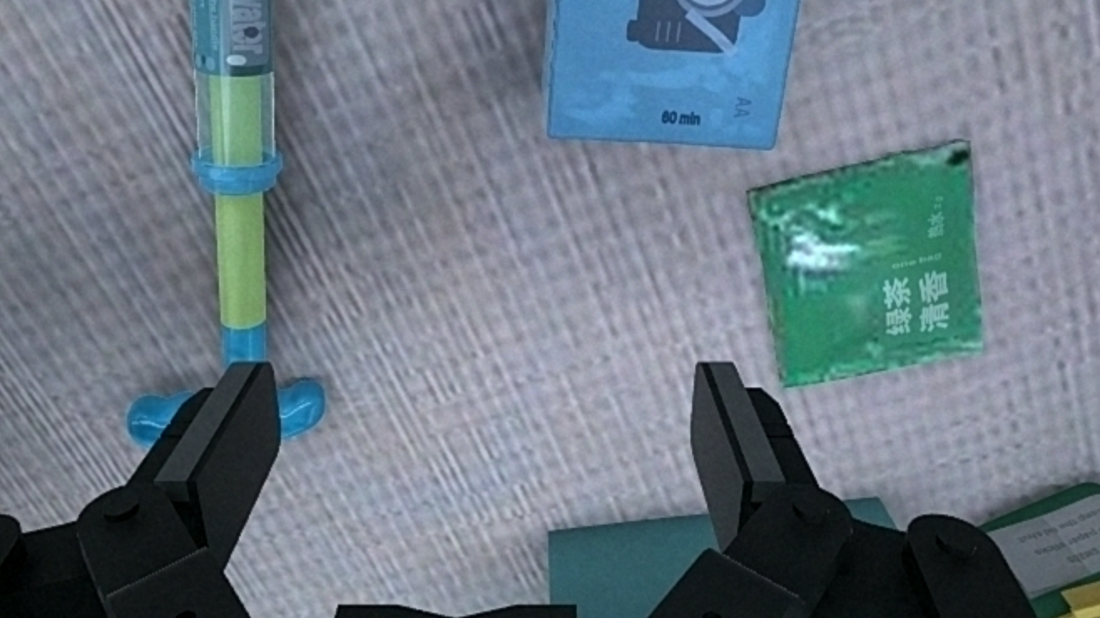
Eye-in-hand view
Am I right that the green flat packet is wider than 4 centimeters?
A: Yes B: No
A
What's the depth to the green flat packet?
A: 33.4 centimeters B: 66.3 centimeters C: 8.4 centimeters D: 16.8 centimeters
A
